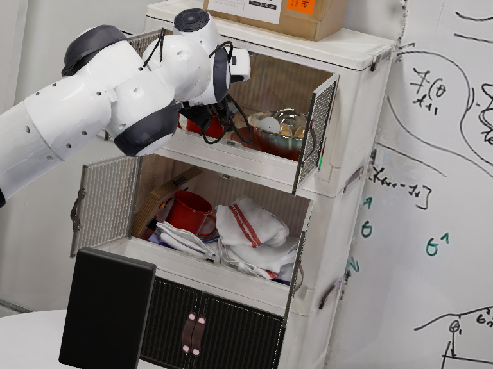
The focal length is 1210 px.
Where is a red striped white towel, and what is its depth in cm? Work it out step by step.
Position in the image: (247, 218)
Opposite edges: (215, 221), (283, 221)
Apparent size = 283 − 215 = 68 px
Real size ≈ 14.7 cm
Distance from the camera = focal length × real size ÷ apparent size = 1210 × 14.7 ÷ 68 = 261.6 cm
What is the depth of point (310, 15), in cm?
244.7
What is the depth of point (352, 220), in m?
2.708
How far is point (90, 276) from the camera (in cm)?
150.9
